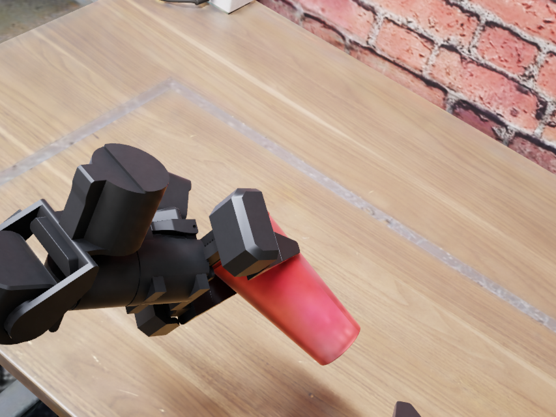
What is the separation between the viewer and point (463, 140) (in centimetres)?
124.5

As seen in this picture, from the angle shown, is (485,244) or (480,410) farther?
(485,244)

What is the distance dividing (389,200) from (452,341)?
0.230 metres

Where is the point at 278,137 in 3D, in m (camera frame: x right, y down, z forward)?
(0.000, -0.100, 1.183)

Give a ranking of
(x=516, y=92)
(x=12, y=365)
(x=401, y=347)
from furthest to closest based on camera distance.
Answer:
(x=516, y=92)
(x=401, y=347)
(x=12, y=365)

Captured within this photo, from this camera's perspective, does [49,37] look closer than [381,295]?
No

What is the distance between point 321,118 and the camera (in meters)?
1.227

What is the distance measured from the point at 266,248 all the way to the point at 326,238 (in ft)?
1.387

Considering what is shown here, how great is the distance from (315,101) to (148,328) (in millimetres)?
590

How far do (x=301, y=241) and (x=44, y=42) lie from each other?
50.6 centimetres

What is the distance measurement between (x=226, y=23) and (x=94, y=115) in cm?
31.4

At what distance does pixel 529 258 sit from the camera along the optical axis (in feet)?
3.592

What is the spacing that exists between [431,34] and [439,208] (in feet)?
0.919

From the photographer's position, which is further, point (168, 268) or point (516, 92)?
point (516, 92)

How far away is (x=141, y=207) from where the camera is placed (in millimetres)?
595

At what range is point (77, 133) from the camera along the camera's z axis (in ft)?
3.682

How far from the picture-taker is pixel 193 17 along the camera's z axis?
4.442ft

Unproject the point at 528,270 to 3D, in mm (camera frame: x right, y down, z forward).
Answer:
(323, 80, 1079)

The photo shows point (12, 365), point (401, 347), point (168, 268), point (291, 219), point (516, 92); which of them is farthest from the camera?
point (516, 92)

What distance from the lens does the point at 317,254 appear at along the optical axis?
3.412 ft

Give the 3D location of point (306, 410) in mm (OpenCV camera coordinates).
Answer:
(29, 211, 884)

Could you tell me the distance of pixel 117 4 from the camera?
1345 millimetres

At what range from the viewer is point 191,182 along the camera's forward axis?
1.093m
